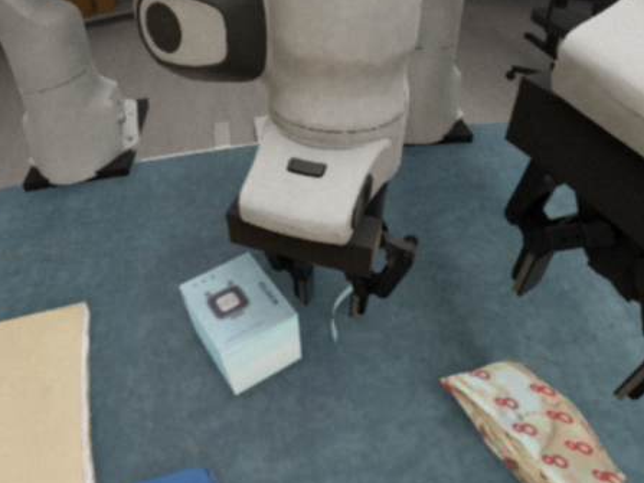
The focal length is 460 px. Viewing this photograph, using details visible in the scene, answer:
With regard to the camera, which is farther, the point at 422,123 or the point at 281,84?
the point at 422,123

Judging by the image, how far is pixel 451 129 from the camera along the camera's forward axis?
0.655 m

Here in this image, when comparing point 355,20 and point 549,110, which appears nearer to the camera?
point 549,110

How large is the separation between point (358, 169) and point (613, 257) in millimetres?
142

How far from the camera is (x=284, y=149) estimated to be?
0.849 feet

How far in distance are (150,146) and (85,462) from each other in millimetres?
1832

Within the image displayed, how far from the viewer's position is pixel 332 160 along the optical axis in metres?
0.252

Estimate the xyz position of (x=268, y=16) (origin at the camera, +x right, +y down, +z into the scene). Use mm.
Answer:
(-28, -115, 216)

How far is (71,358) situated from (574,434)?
1.481 ft

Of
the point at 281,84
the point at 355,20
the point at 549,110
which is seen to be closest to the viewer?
the point at 549,110

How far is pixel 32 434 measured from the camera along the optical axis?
335 millimetres

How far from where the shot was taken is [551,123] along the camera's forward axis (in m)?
0.129

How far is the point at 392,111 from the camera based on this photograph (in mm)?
251

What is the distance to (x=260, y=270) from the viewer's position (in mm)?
392

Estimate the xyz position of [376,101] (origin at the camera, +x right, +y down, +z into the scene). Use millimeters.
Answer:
(29, -76, 242)

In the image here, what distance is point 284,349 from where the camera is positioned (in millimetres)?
382

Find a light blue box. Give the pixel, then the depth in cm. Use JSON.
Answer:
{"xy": [247, 348], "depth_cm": 34.6}

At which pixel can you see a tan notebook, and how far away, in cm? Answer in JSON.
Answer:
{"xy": [39, 362], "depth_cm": 38.7}

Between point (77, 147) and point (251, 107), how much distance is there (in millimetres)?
1700
